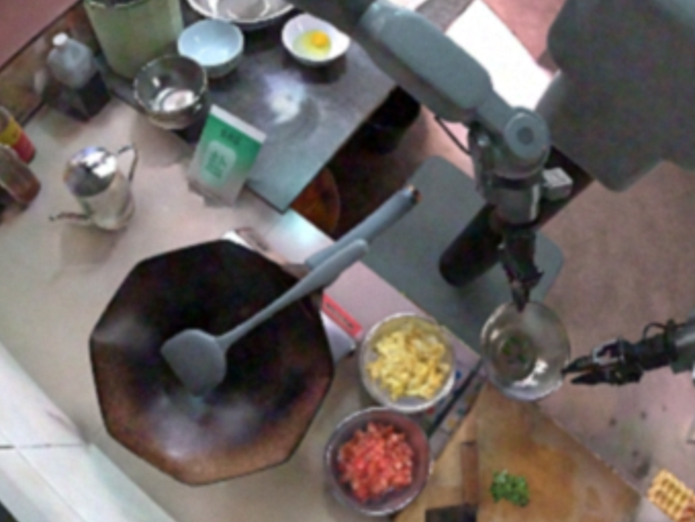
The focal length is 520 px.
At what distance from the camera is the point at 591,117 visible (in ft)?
2.287

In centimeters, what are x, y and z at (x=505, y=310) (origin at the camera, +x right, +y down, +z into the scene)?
(26.1, 7.9, 82.5)

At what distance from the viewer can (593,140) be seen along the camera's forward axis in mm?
728

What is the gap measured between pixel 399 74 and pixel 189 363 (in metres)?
0.486

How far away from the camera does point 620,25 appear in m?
0.528

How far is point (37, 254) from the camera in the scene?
901 millimetres

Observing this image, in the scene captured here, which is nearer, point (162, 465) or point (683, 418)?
point (162, 465)

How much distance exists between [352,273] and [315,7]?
1.680 ft

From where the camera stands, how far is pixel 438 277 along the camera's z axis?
1509 mm

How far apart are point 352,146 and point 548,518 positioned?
144.8 cm

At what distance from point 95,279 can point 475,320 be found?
40.97 inches

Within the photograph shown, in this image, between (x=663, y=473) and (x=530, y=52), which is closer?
(x=663, y=473)

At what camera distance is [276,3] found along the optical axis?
45.13 inches

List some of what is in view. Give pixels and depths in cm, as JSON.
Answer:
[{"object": "green utensil holder", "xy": [148, 15], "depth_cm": 85.9}, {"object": "wok", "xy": [293, 363], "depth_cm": 72.4}]

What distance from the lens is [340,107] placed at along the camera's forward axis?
106.4cm

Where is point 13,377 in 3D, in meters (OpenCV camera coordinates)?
(-0.564, 0.203, 0.738)

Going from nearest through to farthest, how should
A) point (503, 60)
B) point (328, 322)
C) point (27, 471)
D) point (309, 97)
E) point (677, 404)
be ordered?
1. point (27, 471)
2. point (328, 322)
3. point (309, 97)
4. point (677, 404)
5. point (503, 60)

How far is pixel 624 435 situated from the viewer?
1700 millimetres
